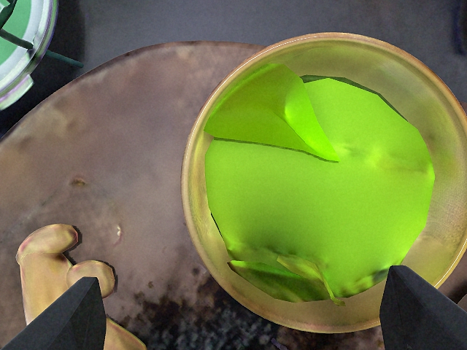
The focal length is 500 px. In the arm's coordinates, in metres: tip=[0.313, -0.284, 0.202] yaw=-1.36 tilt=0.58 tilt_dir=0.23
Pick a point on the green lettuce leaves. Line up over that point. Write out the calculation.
Green lettuce leaves: at (293, 216)
Where the gripper would land: (240, 231)
Offset right in the picture ≈ 0.022 m
Offset up in the picture ≈ 0.007 m
Picture right, in the arm's axes = (cos(yaw), sin(yaw)) = (cos(-1.36), sin(-1.36)) = (0.209, -0.978)
Picture up, in the arm's axes = (-sin(yaw), cos(yaw)) = (0.978, 0.209)
Move = offset right × picture right + offset up × picture up = 0.022 × (0.209, -0.978) + 0.007 × (0.978, 0.209) = (0.011, -0.020) m
Goal = tip + move = (0.313, -0.284) + (0.011, -0.020) = (0.324, -0.304) m
Length of the move = √(0.011² + (-0.020)²) = 0.023 m
Lined up already (within 0.02 m)? 0.023 ≥ 0.02, so no
